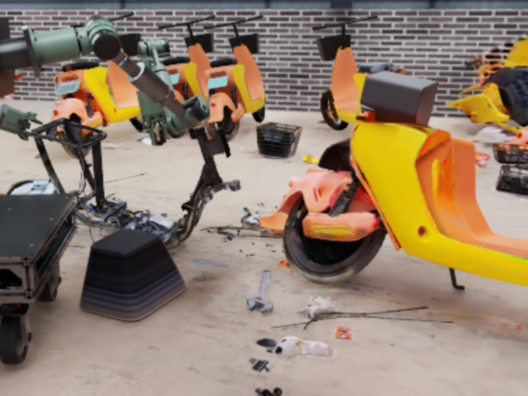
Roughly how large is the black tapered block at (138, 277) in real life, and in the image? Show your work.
Physical size ≈ 37.5 cm
Edges: (87, 267), (187, 287)
Apparent size = √((187 − 87)² + (287 − 267)²) = 102 px
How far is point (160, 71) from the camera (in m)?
2.065
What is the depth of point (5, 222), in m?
1.770
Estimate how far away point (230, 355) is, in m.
1.749
